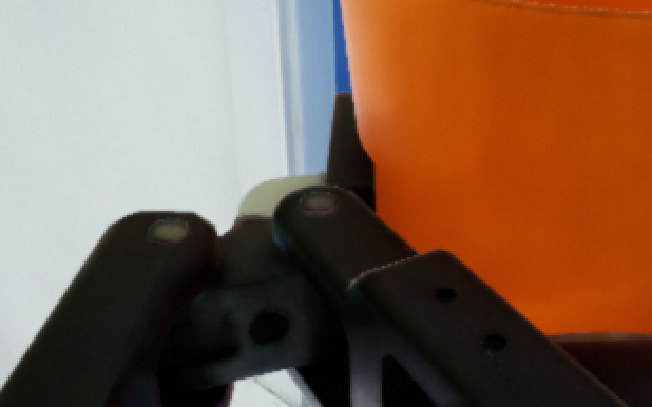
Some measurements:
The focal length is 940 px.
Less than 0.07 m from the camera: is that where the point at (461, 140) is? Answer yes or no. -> no
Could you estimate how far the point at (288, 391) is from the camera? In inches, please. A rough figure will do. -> about 61 in
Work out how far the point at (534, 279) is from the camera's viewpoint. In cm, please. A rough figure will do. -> about 12 cm
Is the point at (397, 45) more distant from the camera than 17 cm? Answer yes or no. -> no
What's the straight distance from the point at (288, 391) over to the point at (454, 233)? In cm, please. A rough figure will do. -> about 145 cm
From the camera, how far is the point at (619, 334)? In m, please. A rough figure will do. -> about 0.10 m
